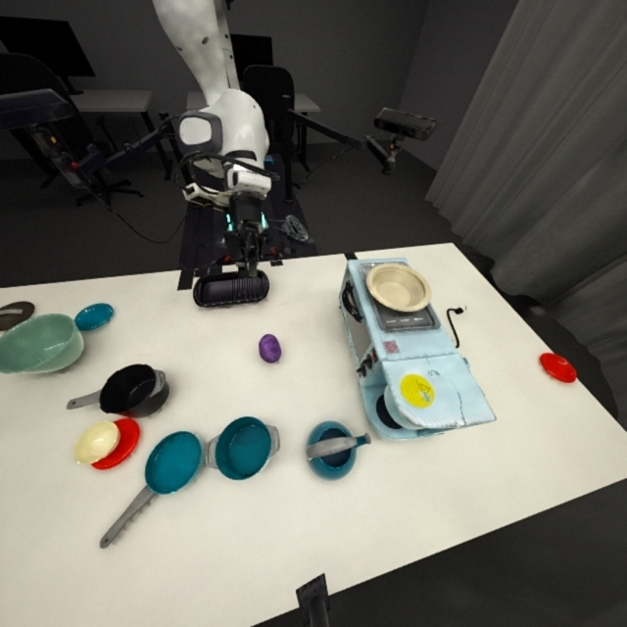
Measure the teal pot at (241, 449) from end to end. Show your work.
Physical size ≈ 11.8 cm
Edge pixels: (224, 429), (263, 468)
Apparent size = √((263 − 224)² + (468 − 429)²) = 55 px
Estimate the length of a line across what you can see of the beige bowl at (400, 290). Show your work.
Physical size ≈ 15.7 cm
Edge pixels: (369, 272), (428, 302)
Apparent size = √((428 − 369)² + (302 − 272)²) = 66 px
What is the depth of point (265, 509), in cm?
45.0
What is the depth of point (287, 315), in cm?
73.7
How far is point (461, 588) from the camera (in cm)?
67.0
